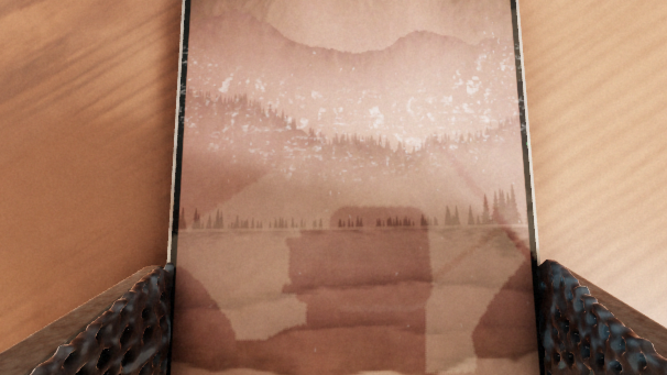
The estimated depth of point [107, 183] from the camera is 4.7 inches.
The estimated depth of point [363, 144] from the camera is 3.9 inches.
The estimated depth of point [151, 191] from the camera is 4.7 inches.
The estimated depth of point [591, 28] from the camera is 4.8 inches.
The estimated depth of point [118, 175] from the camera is 4.7 inches.
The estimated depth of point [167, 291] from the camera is 3.8 inches.
